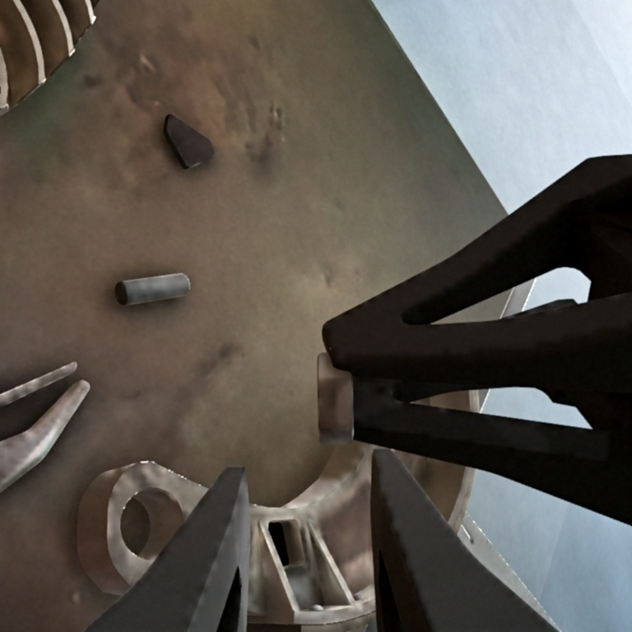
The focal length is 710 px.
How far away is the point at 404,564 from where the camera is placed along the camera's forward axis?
7.5 centimetres

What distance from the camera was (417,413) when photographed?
0.144 m

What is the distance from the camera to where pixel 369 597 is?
0.886 feet

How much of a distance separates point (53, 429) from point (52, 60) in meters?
0.135

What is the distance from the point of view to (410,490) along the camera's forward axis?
92 mm

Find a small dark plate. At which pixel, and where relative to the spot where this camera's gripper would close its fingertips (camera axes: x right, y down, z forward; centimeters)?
[201, 150], offset (-5.3, -10.5, 22.1)

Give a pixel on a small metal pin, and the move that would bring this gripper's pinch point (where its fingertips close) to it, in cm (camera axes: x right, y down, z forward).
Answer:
(172,284), offset (-5.9, -4.0, 18.3)

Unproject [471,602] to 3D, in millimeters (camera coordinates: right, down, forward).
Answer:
(15, 27, 67)

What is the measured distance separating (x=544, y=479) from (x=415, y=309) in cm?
4.1

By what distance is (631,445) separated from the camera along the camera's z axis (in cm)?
13.7

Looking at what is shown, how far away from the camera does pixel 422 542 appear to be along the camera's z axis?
0.257 feet

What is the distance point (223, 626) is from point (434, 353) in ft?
0.186

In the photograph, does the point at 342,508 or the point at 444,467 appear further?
the point at 444,467

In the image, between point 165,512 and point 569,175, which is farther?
point 165,512

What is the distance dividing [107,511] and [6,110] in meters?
0.140

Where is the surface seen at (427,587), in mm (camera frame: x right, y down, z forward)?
(11, 26, 69)

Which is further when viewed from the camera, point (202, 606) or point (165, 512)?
point (165, 512)

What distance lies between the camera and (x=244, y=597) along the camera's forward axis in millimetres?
106

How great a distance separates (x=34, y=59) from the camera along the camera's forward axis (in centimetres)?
24.8
